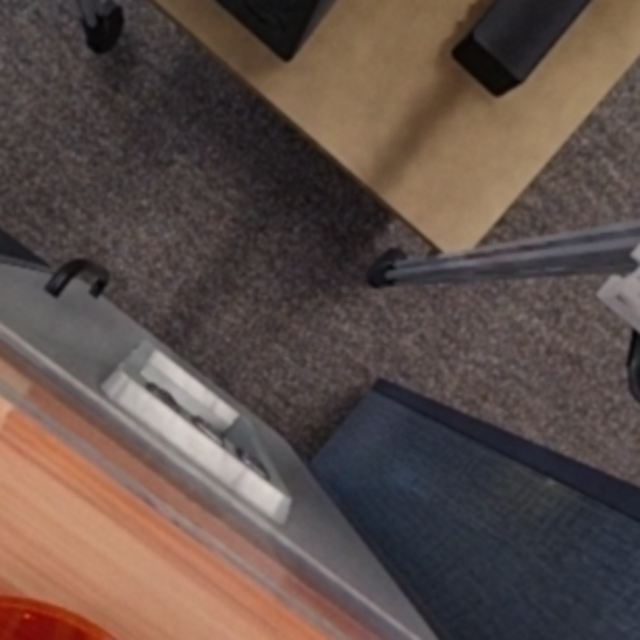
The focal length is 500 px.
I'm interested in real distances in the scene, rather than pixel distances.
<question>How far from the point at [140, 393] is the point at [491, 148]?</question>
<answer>0.423 m</answer>
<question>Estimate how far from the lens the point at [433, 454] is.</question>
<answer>0.517 m</answer>
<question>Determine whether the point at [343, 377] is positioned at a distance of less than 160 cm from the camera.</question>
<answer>Yes</answer>
